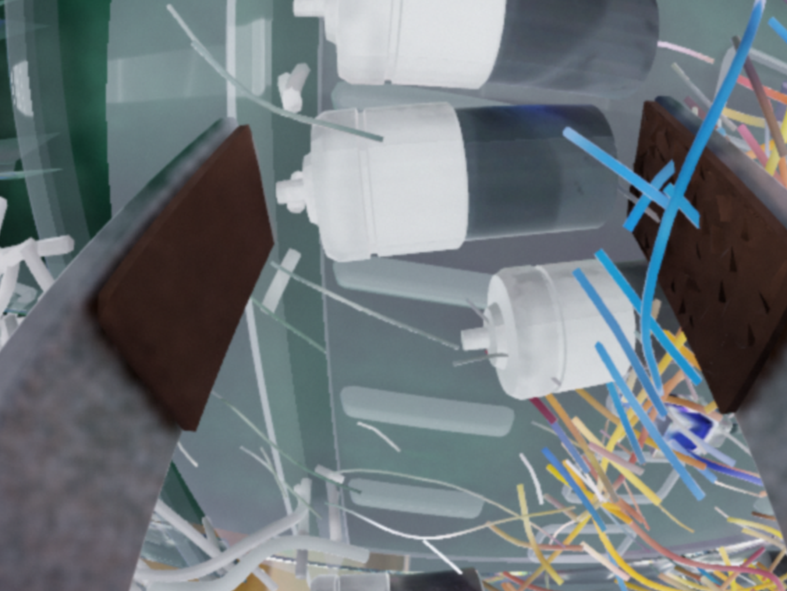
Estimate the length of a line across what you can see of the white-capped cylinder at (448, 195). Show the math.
True size ≈ 2.5 cm
Endpoints: (438, 101), (455, 247)
Size in pixels = √((455 − 438)² + (247 − 101)²) = 147 px
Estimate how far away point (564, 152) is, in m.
0.078
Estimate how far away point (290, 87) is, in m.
0.083
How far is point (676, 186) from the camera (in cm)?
6.2
